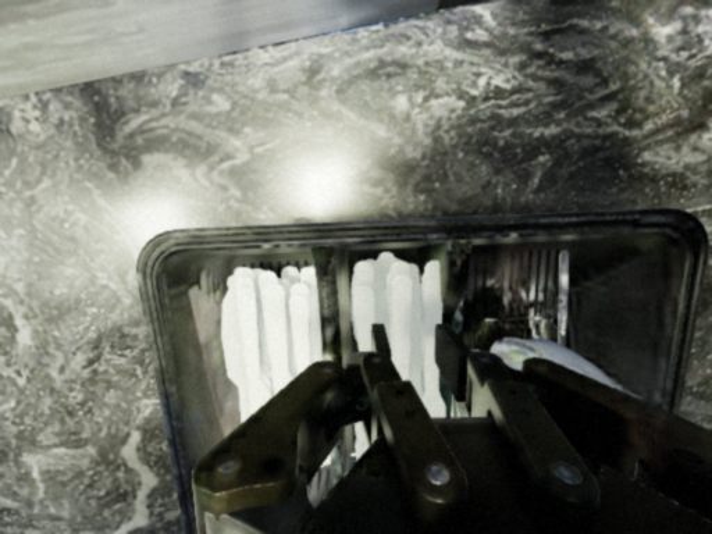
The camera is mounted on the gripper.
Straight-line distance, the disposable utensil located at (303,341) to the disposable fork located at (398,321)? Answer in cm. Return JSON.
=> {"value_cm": 6.9}
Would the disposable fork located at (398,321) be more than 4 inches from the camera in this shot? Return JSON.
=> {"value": true}
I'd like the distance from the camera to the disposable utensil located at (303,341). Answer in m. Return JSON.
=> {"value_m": 0.215}
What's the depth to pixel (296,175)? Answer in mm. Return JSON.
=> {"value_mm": 233}
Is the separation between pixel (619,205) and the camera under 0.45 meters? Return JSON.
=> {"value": true}
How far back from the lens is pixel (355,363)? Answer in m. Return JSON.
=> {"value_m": 0.127}
